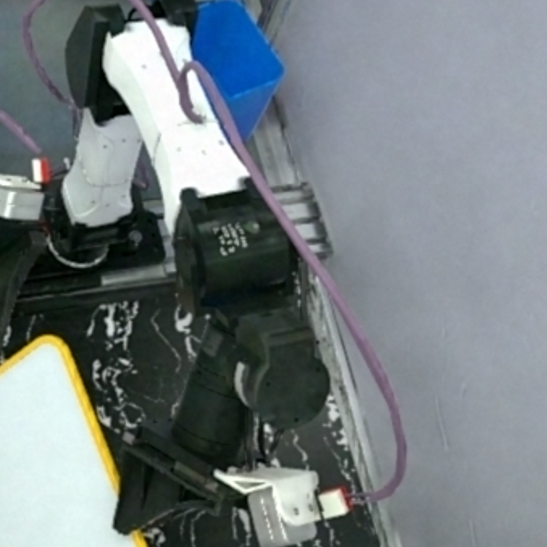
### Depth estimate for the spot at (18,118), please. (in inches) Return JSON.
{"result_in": 52.6}

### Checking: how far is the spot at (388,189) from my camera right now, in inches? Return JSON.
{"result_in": 47.9}

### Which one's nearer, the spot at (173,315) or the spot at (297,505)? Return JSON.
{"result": "spot at (297,505)"}

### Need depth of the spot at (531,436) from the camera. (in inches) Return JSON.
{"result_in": 40.0}

